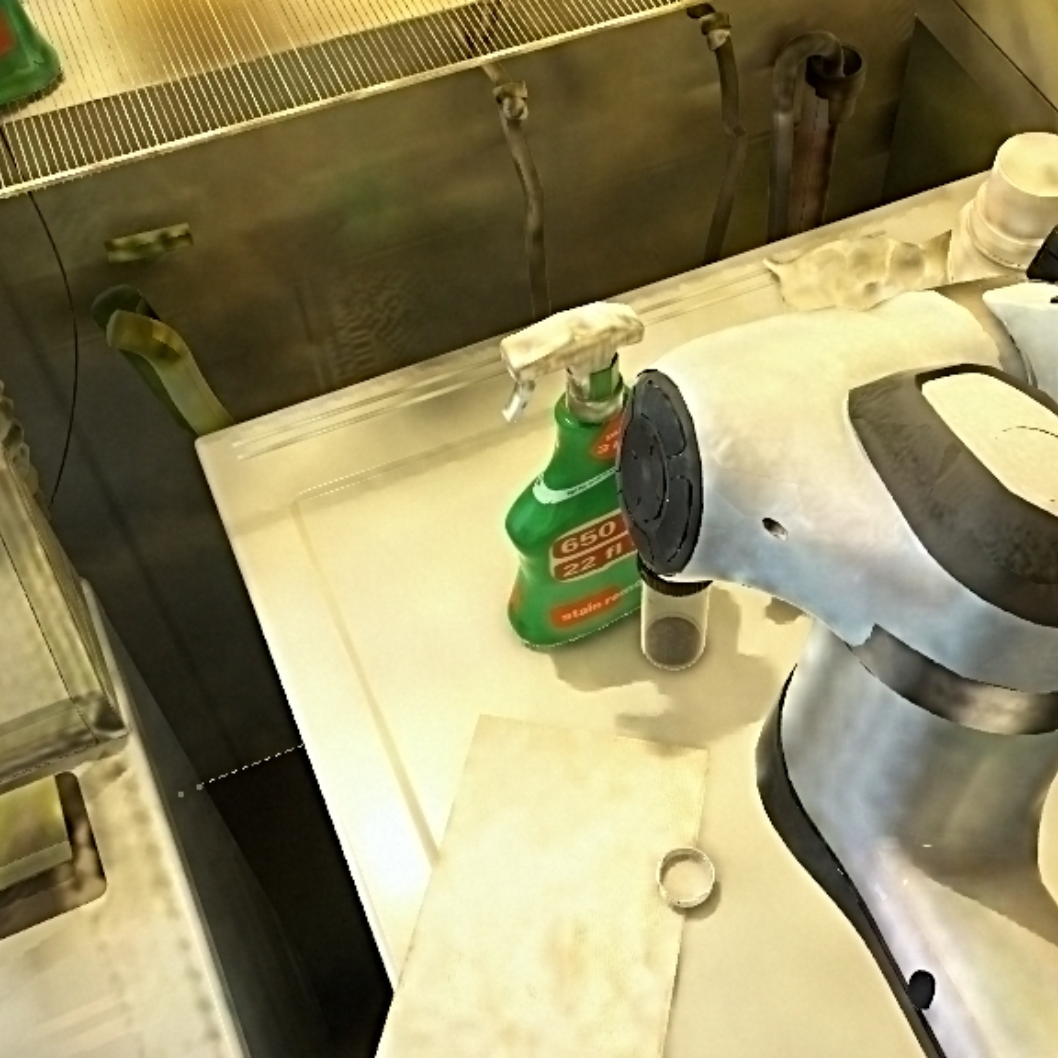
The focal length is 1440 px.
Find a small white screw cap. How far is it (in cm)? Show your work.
Location: (695, 875)
Edges: (685, 847), (685, 906)
Size in pixels = 906 - 847 = 59 px
Actual size: about 3.6 cm
Depth = focal length * actual size / size in pixels = 1440 * 3.6 / 59 = 87.9 cm
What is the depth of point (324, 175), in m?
1.271
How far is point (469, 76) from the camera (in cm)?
125.7
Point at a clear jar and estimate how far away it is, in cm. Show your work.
Location: (682, 616)
Edges: (641, 623), (707, 627)
Size in pixels = sqrt((707 - 641)^2 + (627 - 623)^2) = 66 px
Actual size: about 4.1 cm
Depth = focal length * actual size / size in pixels = 1440 * 4.1 / 66 = 89.5 cm
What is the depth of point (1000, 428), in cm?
43.9
